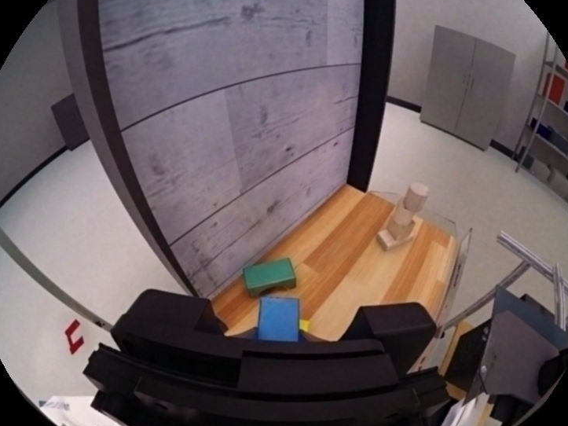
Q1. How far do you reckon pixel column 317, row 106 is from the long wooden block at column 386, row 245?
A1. approximately 8 in

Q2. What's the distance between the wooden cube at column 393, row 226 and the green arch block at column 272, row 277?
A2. approximately 7 in

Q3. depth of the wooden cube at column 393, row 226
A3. approximately 12 in

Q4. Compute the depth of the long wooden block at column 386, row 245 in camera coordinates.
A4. approximately 12 in

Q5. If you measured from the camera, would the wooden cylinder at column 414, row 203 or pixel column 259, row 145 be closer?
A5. pixel column 259, row 145

